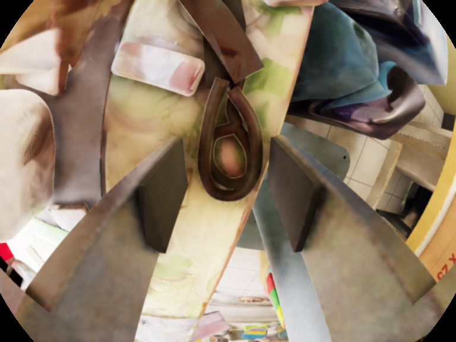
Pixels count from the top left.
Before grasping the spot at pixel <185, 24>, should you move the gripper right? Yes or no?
no
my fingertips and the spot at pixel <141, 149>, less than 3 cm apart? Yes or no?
no
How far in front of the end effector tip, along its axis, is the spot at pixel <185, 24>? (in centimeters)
1.6 cm
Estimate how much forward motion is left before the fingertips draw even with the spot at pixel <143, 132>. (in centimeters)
1.1 cm
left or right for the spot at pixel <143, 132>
left
